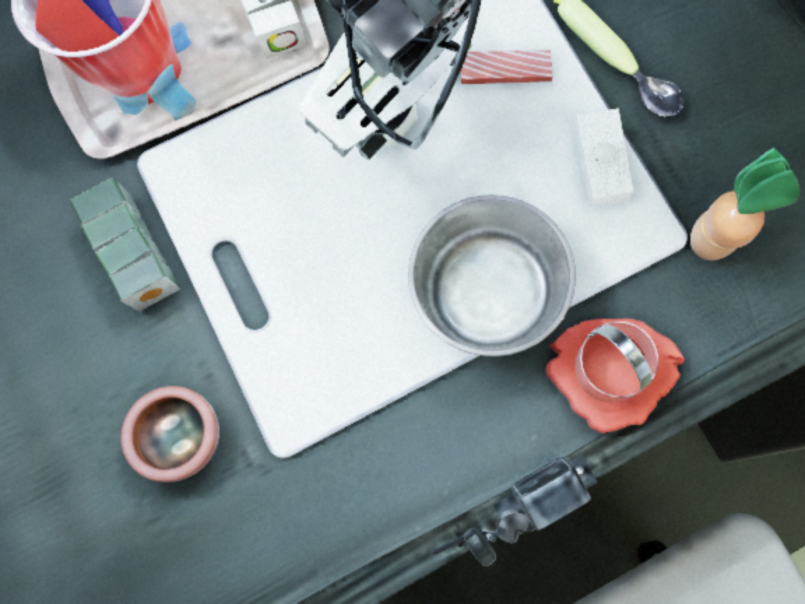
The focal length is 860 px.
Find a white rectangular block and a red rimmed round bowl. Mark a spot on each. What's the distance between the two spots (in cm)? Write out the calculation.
White rectangular block: pixel (603, 158), depth ≈ 66.9 cm
Red rimmed round bowl: pixel (150, 439), depth ≈ 63.9 cm
Offset in the image plane ≈ 40.4 cm
Depth offset = 66.9 − 63.9 = 3.0 cm
Straight-line distance = √(offset in the image plane² + depth offset²) = √(40.4² + 3.0²) = 40.5 cm
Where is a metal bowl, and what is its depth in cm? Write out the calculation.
Position in the image: (484, 256)
Edges: (408, 275), (575, 275)
Span in pixels = 575 − 408 = 167 px
Actual span ≈ 12.1 cm
Distance = focal length × actual span ÷ span in pixels = 860 × 12.1 ÷ 167 = 62.3 cm
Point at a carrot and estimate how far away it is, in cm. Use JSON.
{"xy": [762, 192], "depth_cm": 57.8}
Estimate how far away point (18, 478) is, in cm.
64.4
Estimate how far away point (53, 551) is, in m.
0.63
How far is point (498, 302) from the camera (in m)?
0.67
